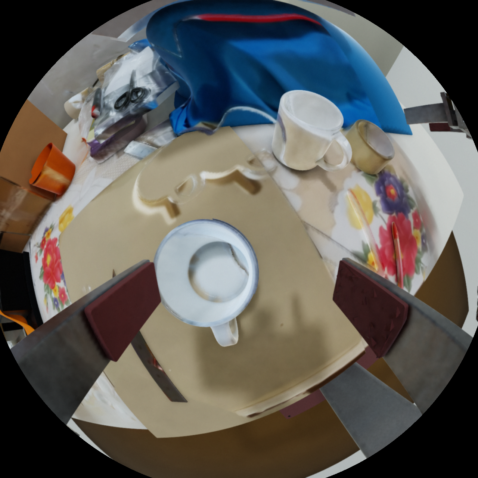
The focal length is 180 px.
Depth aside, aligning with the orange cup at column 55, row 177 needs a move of four hundred three millimetres to the left and one hundred twenty millimetres up.
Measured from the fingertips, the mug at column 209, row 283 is one hundred forty-two millimetres away.
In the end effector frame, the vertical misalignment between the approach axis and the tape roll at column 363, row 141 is one hundred forty-three millimetres up.
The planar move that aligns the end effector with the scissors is one hundred ninety-eight millimetres to the left and two hundred fifty-four millimetres up.
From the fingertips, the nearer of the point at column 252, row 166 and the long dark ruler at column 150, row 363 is the point at column 252, row 166.
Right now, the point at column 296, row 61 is three hundred fifteen millimetres from the gripper tips.
